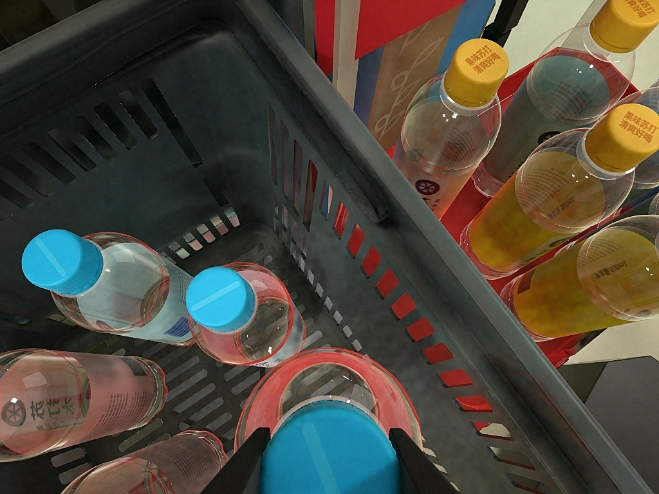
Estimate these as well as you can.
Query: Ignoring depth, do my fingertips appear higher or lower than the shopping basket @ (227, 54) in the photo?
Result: lower
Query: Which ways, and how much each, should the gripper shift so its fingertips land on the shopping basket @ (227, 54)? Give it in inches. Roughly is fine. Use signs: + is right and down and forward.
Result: [-2, -4, +7]
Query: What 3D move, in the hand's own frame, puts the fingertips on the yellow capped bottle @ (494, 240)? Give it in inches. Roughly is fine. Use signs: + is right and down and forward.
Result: [+5, +1, +9]
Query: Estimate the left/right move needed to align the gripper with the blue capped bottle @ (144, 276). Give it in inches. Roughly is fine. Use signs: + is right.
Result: -4
